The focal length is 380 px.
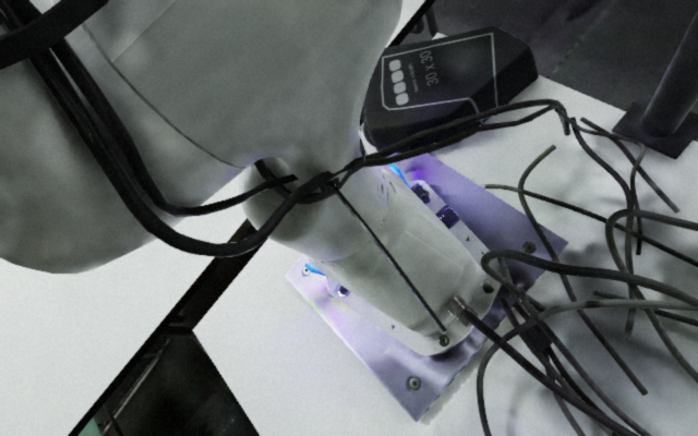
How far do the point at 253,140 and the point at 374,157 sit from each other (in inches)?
4.22

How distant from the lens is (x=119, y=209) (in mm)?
172

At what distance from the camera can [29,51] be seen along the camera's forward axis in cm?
11.3

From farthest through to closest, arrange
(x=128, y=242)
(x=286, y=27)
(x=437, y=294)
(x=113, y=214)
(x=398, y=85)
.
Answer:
(x=398, y=85) → (x=437, y=294) → (x=128, y=242) → (x=113, y=214) → (x=286, y=27)

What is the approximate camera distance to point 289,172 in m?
0.243

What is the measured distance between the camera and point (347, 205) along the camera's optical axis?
230 millimetres

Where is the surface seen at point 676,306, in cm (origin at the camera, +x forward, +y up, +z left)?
(29.2, -6.9, -25.3)

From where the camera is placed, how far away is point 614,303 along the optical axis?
1.018 feet

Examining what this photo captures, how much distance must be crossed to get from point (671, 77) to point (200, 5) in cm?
41.0

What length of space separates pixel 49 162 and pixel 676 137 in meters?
0.548

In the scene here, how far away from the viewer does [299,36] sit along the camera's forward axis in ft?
0.493

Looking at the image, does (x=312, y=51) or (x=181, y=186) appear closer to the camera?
(x=312, y=51)

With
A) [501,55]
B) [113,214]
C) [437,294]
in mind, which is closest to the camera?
[113,214]

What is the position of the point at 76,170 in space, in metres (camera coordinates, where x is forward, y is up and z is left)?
(0.150, 0.019, 0.108)

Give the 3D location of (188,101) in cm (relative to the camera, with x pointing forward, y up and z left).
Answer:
(15.2, 4.7, 6.5)

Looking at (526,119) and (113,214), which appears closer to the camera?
(113,214)

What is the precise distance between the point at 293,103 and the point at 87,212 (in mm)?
102

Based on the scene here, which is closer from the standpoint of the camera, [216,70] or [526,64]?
[216,70]

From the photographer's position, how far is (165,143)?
6.26 inches

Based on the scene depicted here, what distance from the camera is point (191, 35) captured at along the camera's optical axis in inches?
5.57

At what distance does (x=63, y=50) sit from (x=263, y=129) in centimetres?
7.6

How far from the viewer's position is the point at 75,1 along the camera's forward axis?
115 mm

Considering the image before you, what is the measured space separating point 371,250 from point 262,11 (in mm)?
242
